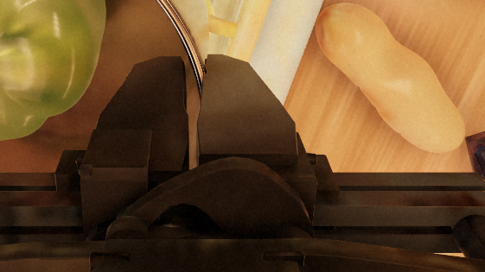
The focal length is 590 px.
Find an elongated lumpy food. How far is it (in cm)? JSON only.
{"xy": [394, 87], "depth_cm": 27.7}
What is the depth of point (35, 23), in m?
0.127
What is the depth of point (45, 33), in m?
0.128
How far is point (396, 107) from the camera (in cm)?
28.1
